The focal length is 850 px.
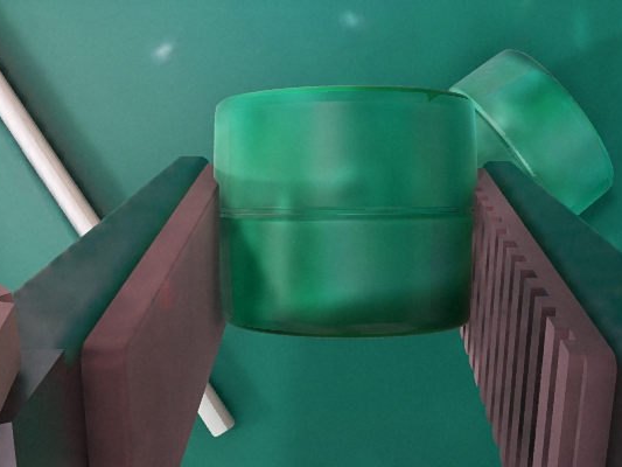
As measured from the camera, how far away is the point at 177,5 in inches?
6.77

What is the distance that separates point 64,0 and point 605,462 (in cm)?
14.8

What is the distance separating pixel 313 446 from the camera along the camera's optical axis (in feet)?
0.570

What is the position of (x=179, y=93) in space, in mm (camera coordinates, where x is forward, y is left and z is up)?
(172, 27, 28)

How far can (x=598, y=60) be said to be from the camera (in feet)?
0.558

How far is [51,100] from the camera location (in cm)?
17.3

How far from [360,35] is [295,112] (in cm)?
8.5

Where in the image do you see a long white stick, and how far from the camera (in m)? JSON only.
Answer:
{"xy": [4, 90], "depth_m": 0.168}

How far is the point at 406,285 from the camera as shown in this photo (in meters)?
0.091

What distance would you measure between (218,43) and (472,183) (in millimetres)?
89

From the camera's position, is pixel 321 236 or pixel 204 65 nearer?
pixel 321 236

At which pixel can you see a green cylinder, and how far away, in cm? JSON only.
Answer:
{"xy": [294, 178], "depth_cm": 9.1}

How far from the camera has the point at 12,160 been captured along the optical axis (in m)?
0.174

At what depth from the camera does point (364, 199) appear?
3.54 inches

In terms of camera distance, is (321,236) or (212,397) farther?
(212,397)

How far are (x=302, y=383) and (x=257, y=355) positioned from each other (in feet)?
0.036

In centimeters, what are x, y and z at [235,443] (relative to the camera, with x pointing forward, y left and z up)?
(17.4, 1.5, -4.3)

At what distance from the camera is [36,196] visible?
17.4 centimetres
